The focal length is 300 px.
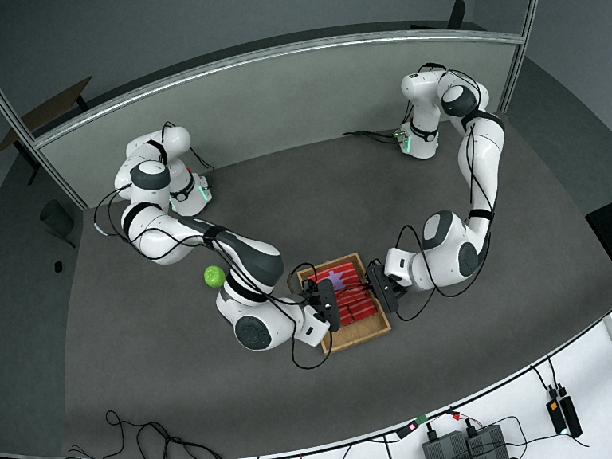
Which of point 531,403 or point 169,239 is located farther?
point 531,403

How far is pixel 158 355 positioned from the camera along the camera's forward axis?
0.910 metres

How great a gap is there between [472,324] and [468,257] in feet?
1.466

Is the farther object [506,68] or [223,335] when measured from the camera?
[506,68]

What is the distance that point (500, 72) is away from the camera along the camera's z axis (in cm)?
122.4

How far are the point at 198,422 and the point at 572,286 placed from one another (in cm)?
142.8

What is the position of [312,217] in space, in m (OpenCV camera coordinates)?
(0.026, -0.044, 1.164)

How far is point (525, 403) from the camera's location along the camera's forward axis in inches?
26.94

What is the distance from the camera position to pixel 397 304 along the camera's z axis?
671 millimetres

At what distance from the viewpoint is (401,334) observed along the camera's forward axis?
0.880m

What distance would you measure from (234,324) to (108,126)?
1.060 m

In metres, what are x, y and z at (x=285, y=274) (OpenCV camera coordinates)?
(-0.070, 0.155, 1.042)

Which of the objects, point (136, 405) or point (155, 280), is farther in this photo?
point (155, 280)

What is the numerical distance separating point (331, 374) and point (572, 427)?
2.853 feet

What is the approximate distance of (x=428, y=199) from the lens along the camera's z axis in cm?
115.4

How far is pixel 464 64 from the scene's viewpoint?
3.846 feet

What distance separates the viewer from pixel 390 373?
2.679 ft

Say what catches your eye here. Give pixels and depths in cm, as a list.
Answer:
- green apple (212, 280): 97.9 cm
